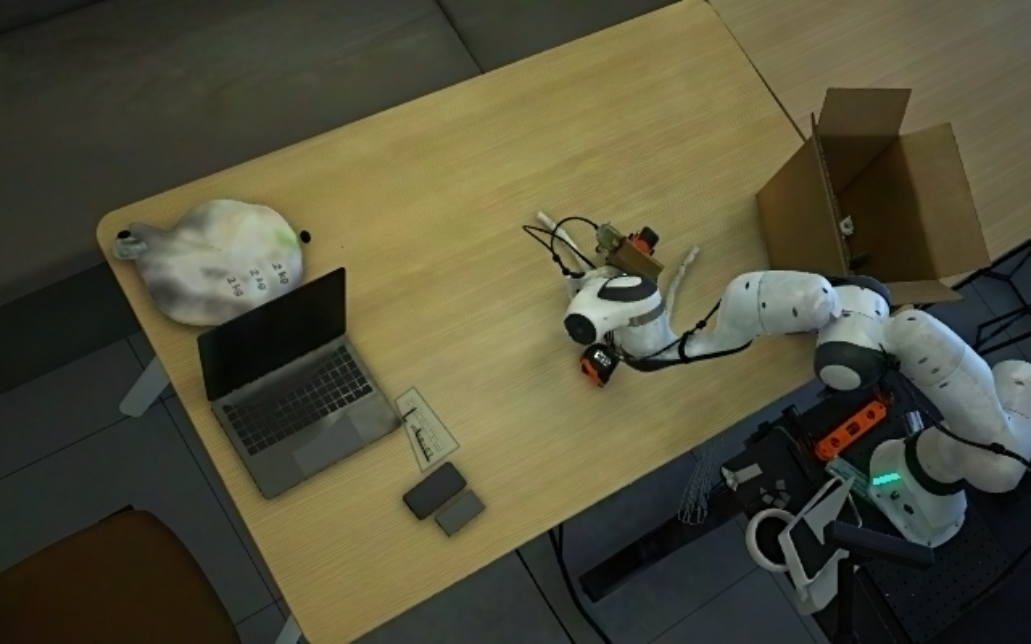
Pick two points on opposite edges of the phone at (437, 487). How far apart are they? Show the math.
Actual size ≈ 11.5 cm
Opposite edges: (411, 509), (458, 471)
Size in pixels = √((458 - 411)² + (509 - 471)²) = 60 px
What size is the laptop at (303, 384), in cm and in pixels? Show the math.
Actual size ≈ 28.8 cm
Opposite edges: (219, 424), (360, 357)
Size in pixels = √((360 - 219)² + (424 - 357)²) = 156 px
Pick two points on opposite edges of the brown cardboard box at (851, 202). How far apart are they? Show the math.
Actual size ≈ 42.8 cm
Opposite edges: (760, 222), (966, 179)
Size in pixels = √((966 - 760)² + (222 - 179)²) = 210 px
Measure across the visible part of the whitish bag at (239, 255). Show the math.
Actual size ≈ 29.0 cm
Opposite edges: (145, 282), (297, 240)
Size in pixels = √((297 - 145)² + (282 - 240)²) = 158 px
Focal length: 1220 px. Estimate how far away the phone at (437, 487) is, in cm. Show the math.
Depth = focal length · actual size / size in pixels = 1220 · 11.5 / 60 = 233.8 cm
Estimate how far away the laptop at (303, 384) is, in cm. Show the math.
Depth = focal length · actual size / size in pixels = 1220 · 28.8 / 156 = 225.2 cm
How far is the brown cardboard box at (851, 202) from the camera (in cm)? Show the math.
Depth = focal length · actual size / size in pixels = 1220 · 42.8 / 210 = 248.6 cm
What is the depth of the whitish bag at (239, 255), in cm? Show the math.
Depth = focal length · actual size / size in pixels = 1220 · 29.0 / 158 = 223.9 cm
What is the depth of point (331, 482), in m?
2.203
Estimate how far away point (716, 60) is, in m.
2.815
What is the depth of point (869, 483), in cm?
242.0
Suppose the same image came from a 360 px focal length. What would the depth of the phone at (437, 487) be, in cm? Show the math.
Depth = focal length · actual size / size in pixels = 360 · 11.5 / 60 = 69.0 cm
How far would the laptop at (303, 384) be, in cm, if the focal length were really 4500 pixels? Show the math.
Depth = focal length · actual size / size in pixels = 4500 · 28.8 / 156 = 830.8 cm
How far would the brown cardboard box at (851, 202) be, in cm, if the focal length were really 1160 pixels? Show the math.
Depth = focal length · actual size / size in pixels = 1160 · 42.8 / 210 = 236.4 cm
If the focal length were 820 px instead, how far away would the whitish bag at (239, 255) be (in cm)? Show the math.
Depth = focal length · actual size / size in pixels = 820 · 29.0 / 158 = 150.5 cm
